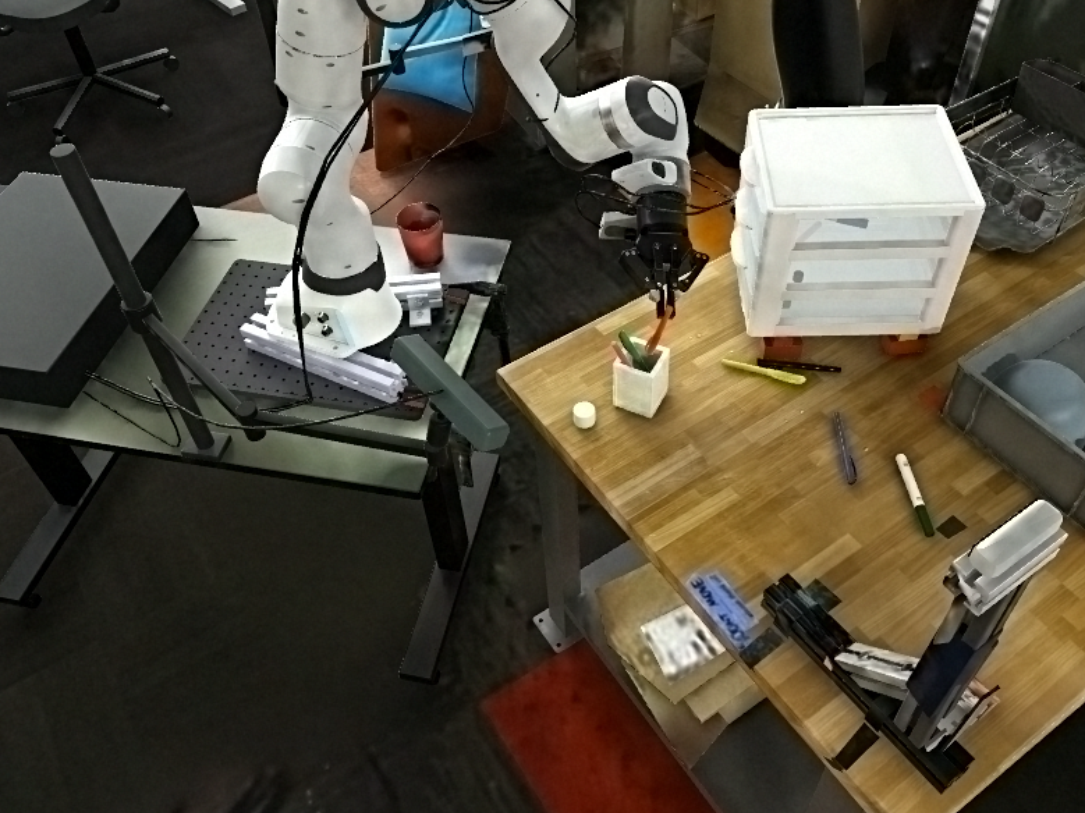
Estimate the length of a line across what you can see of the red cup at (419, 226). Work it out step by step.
Physical span: about 11.9 cm
Edge pixels: (418, 203), (421, 268)
Apparent span = sqrt((421 - 418)^2 + (268 - 203)^2) = 65 px
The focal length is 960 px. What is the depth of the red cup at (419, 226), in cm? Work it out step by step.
Distance = focal length * physical span / apparent span = 960 * 11.9 / 65 = 175.8 cm
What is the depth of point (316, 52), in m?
1.192
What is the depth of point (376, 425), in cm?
153.4
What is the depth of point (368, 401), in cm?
155.2
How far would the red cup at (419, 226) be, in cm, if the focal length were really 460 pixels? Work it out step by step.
Distance = focal length * physical span / apparent span = 460 * 11.9 / 65 = 84.2 cm
